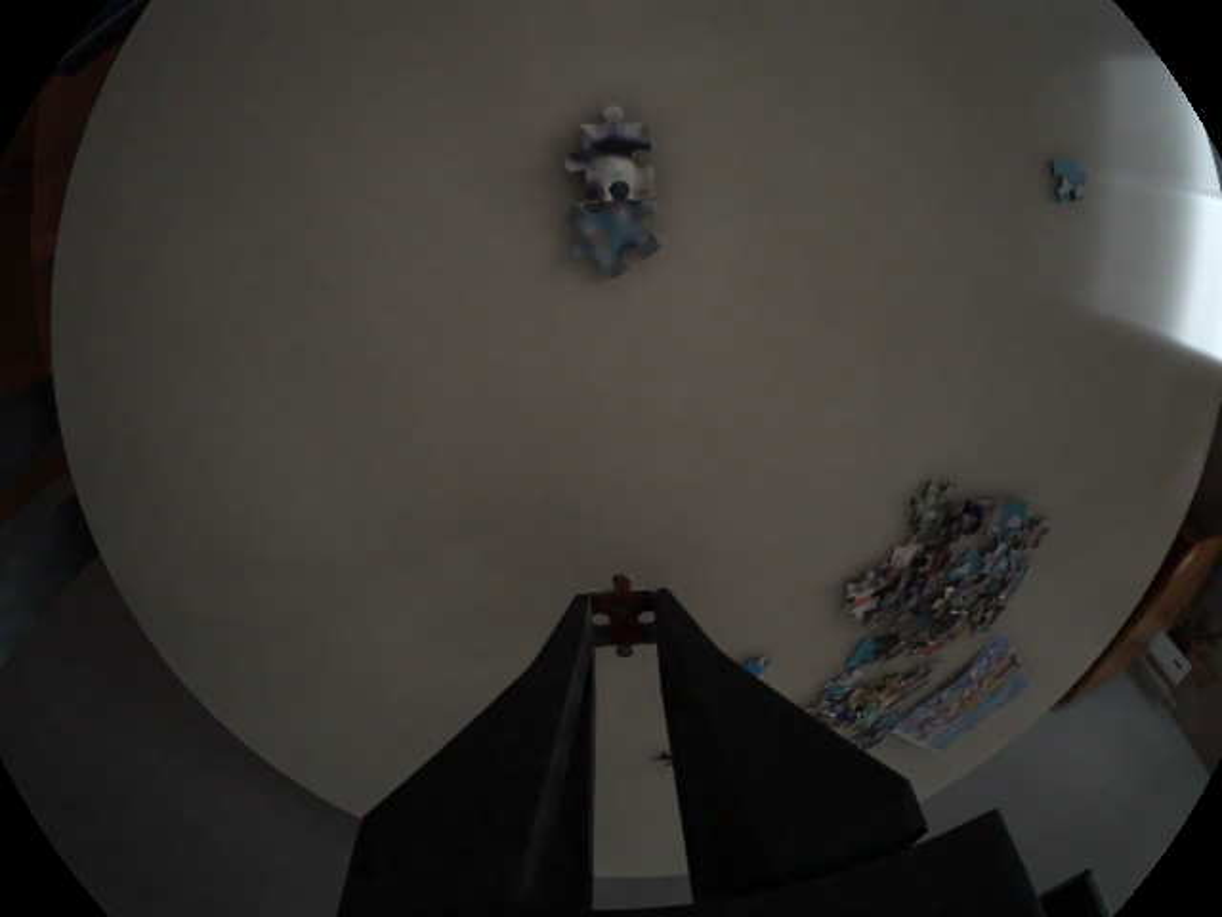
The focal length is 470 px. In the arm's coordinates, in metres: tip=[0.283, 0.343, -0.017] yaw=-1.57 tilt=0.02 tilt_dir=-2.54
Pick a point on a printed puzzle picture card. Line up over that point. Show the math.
Printed puzzle picture card: at (995, 684)
Spot straight below the gripper: (616, 523)
Error right in the picture ≈ 0.256 m
Error up in the picture ≈ -0.173 m
Picture right, in the arm's axes = (cos(yaw), sin(yaw)) = (cos(-1.57), sin(-1.57)) = (0.001, -1.000)
Picture up, in the arm's axes = (-sin(yaw), cos(yaw)) = (1.000, 0.001)
Move = error right · picture right + error up · picture up = 0.256 · (0.001, -1.000) + (-0.173) · (1.000, 0.001) = (-0.173, -0.256) m
Target = tip + move = (0.283, 0.343) + (-0.173, -0.256) = (0.110, 0.087) m
Length of the move = √((-0.173)² + (-0.256)²) = 0.309 m
Lined up before moving (within 0.02 m)? 0.309 ≥ 0.02, so no
